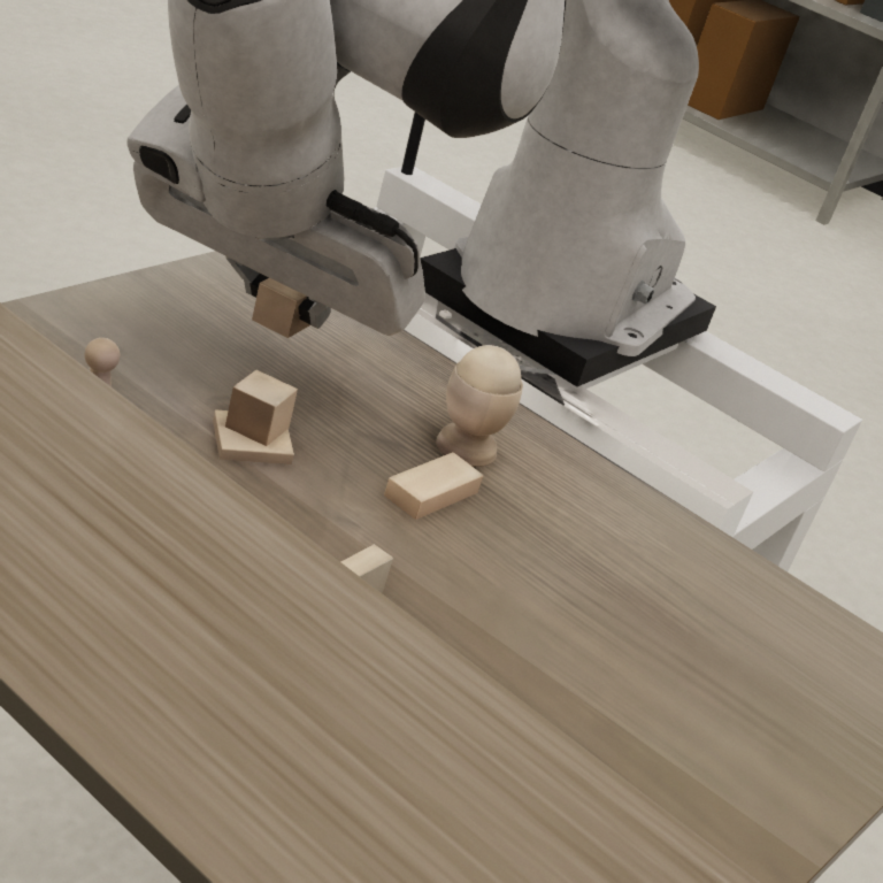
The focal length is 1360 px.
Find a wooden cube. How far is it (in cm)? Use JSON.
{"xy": [252, 396], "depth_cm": 83.5}
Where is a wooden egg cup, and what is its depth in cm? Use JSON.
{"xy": [480, 421], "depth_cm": 88.1}
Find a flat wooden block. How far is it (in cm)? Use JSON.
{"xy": [448, 480], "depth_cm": 85.7}
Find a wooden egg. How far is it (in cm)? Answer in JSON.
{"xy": [492, 367], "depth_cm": 87.0}
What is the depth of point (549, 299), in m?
1.028
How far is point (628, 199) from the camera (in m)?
1.001
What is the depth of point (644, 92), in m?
0.953
